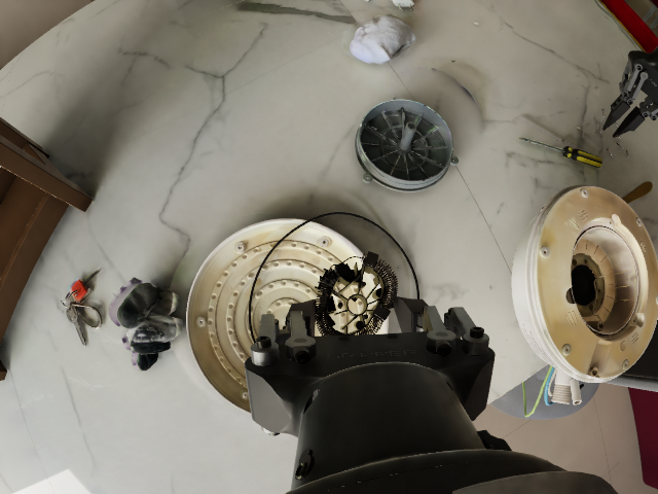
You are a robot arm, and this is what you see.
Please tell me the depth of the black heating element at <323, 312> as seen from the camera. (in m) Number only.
0.212
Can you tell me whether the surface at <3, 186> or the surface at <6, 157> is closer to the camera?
surface at <6, 157>
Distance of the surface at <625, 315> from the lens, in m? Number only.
0.242
